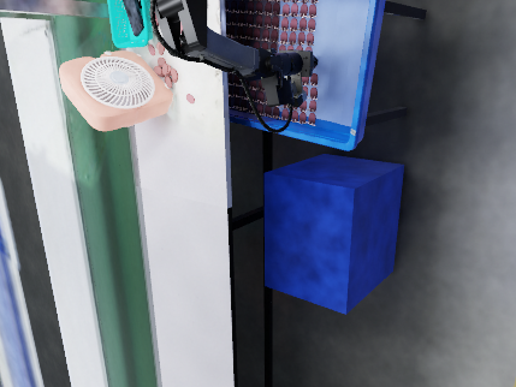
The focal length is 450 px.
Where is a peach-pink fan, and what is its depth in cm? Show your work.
Location: (122, 102)
Edge pixels: (69, 100), (159, 79)
Apparent size = sqrt((159 - 69)^2 + (100 - 79)^2) = 92 px
True size ≈ 26.4 cm
Distance = focal length * true size / apparent size = 450 * 26.4 / 92 = 129.1 cm
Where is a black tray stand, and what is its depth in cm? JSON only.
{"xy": [396, 7], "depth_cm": 135.3}
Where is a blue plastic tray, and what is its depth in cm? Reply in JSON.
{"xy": [377, 6], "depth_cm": 107.6}
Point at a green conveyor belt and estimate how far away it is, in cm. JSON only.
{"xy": [131, 349], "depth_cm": 196.3}
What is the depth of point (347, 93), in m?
1.261
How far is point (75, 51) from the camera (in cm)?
159.4
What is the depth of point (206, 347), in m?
1.635
